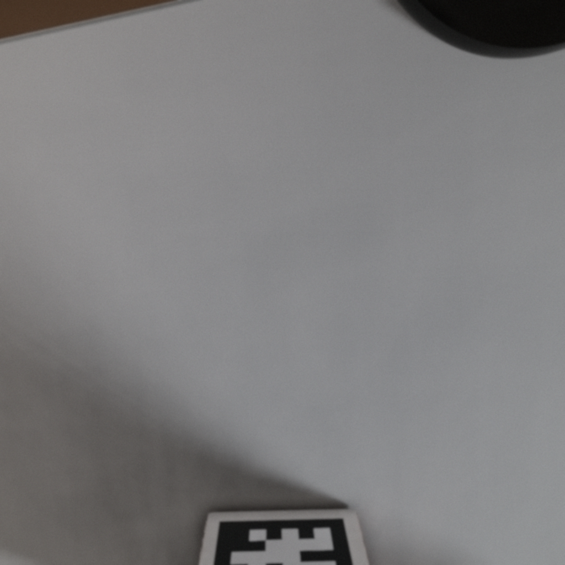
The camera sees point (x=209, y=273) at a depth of 13.6 cm.
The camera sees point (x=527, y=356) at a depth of 14.3 cm.
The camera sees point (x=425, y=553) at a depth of 15.4 cm.
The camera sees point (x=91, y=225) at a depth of 13.3 cm.
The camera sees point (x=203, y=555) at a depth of 13.2 cm.
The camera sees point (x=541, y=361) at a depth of 14.3 cm.
